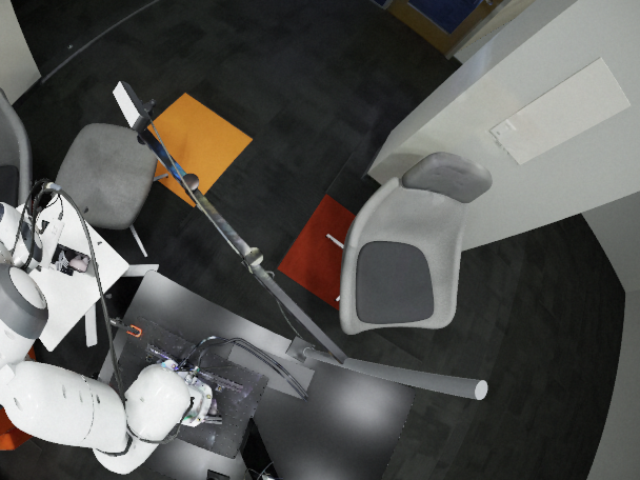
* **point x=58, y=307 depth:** 33 inches.
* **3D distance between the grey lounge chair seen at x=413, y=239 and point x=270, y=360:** 44 inches.
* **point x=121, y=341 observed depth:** 31 inches.
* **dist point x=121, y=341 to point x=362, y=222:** 42 inches.
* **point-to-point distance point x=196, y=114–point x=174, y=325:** 61 inches.
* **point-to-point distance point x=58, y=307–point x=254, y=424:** 31 inches.
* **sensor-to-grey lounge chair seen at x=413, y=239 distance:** 69 inches.
